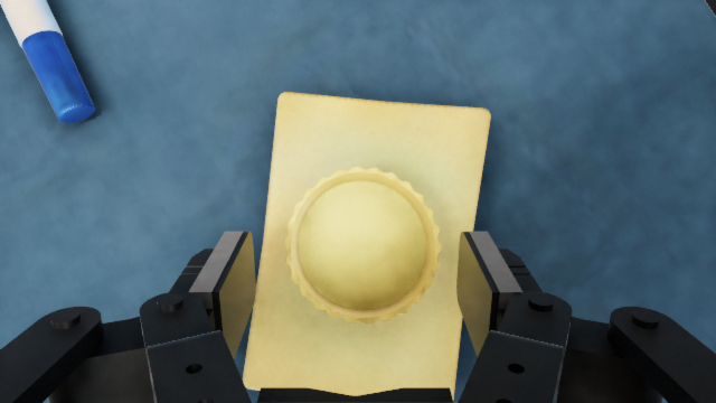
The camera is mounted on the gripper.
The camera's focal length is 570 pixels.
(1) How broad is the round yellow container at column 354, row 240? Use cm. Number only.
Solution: 4.7
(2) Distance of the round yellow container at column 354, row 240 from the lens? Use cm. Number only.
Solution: 18.2
